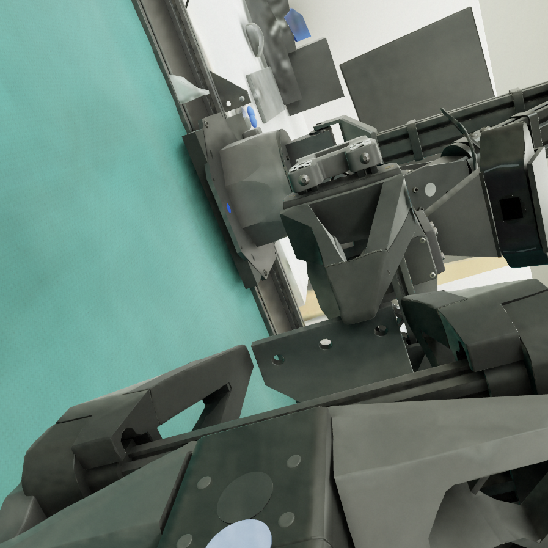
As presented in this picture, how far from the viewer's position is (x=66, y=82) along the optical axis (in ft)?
1.351

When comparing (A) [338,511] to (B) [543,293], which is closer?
(A) [338,511]

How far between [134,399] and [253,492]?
0.070 m

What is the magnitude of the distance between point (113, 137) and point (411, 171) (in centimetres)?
24.9

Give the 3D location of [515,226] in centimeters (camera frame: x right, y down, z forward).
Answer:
(14.5, -2.8, 30.3)

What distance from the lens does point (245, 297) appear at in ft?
2.127

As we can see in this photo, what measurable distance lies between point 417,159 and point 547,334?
1.740 feet

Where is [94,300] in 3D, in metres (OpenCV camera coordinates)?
(-0.118, 0.018, 0.359)

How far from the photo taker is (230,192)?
606 mm

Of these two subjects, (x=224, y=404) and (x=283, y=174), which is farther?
(x=283, y=174)

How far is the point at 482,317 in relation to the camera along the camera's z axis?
114 millimetres

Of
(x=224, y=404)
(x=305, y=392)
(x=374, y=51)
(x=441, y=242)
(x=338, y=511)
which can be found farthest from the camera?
(x=374, y=51)

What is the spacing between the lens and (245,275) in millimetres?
615

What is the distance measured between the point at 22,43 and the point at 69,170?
88 mm

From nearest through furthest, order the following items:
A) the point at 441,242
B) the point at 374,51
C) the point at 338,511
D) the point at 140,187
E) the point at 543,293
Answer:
the point at 338,511, the point at 543,293, the point at 441,242, the point at 140,187, the point at 374,51

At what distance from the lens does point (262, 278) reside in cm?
65.5

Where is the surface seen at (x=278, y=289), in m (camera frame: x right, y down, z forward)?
(0.008, 0.026, 0.840)

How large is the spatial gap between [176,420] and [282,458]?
0.346 metres

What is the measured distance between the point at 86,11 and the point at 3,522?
1.533ft

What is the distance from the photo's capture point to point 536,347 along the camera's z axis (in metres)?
0.103

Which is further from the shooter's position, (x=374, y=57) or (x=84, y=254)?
(x=374, y=57)

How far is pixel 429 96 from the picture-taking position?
1.319 meters

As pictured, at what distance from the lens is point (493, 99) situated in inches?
22.12
